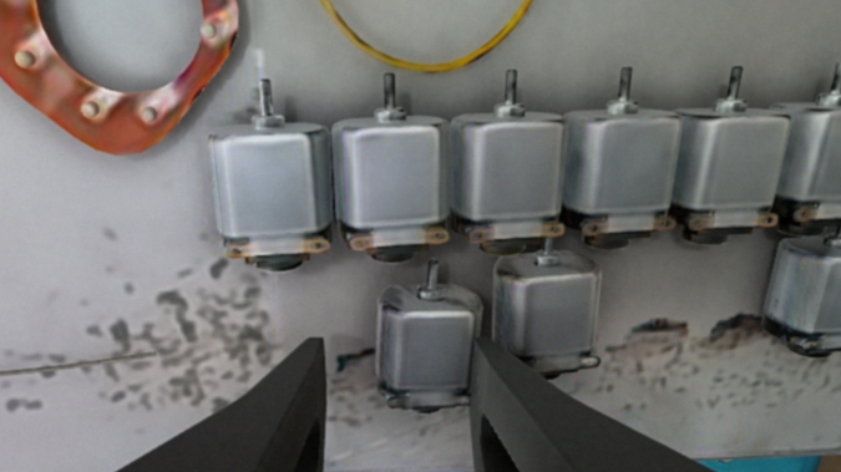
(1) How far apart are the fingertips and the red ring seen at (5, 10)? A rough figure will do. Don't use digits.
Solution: Three inches.
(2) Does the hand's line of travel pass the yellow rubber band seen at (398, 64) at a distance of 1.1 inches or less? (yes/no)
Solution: No.
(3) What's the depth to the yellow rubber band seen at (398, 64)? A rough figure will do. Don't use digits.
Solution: Four inches.
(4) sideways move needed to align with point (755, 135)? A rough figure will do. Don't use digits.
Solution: Right: two inches.
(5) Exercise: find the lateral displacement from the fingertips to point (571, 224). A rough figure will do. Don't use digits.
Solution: Right: one inch.
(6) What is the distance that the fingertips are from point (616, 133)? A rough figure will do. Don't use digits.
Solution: Two inches.
